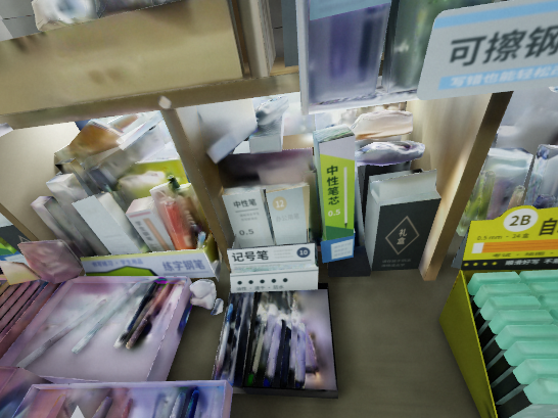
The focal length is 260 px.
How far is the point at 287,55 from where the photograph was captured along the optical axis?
10.29 inches

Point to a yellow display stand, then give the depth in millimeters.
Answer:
(503, 242), 301 millimeters

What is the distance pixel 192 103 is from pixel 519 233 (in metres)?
0.379

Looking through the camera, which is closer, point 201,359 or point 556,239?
point 556,239

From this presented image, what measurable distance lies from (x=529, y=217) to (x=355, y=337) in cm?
26.2

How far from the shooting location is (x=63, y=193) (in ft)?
1.373

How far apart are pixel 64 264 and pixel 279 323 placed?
14.73 inches

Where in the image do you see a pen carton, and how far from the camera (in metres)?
[293,220], 0.419 metres

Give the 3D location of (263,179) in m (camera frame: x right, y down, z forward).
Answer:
(-0.025, -0.045, 0.391)

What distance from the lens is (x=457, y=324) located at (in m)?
0.346

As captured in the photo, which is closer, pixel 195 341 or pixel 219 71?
pixel 219 71

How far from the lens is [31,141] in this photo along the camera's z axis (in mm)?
439

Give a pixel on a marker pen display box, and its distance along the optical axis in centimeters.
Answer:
[246, 309], 43.8 centimeters

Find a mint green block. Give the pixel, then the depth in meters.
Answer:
[540, 277], 0.302 meters

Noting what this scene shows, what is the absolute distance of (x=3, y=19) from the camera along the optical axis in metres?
0.288

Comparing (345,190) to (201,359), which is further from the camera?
(201,359)

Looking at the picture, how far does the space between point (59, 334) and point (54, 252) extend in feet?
0.437

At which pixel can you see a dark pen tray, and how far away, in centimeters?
(308,308), 42.6 centimeters

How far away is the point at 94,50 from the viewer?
0.249 m

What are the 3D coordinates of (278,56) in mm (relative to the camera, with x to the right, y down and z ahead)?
(-1, -177, 300)

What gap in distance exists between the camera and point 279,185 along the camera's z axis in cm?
38.9

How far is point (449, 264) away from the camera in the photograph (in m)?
0.468
